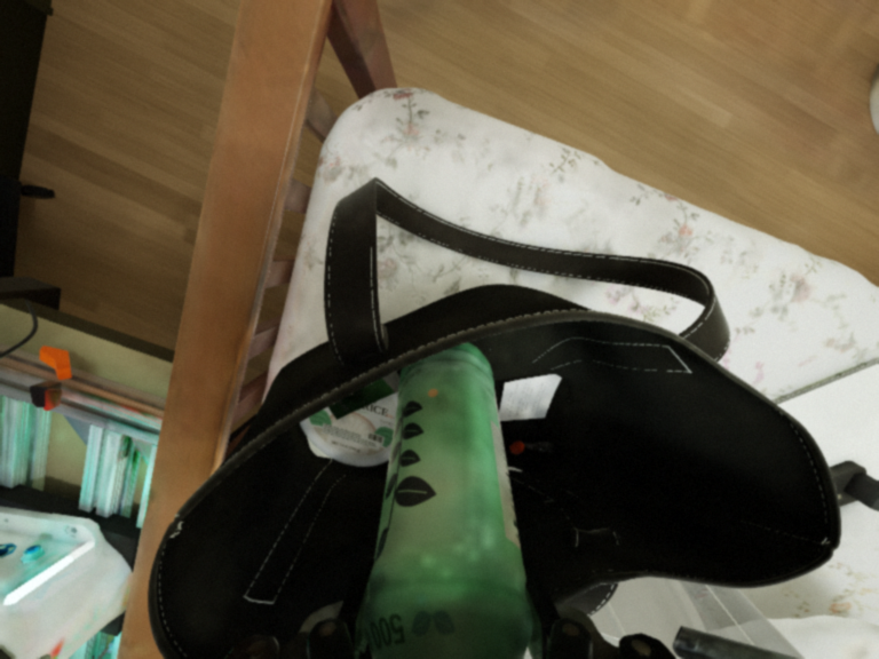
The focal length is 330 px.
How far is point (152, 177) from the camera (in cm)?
115.7
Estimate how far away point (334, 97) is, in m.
1.09
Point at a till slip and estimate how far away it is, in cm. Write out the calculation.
Pixel: (530, 399)
Opposite edges: (501, 399), (553, 395)
Apparent size = √((553 − 501)² + (399 − 395)²) = 52 px
True size ≈ 7.1 cm
Distance from the camera = focal length × true size / apparent size = 330 × 7.1 / 52 = 45.1 cm
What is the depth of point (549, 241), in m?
0.41
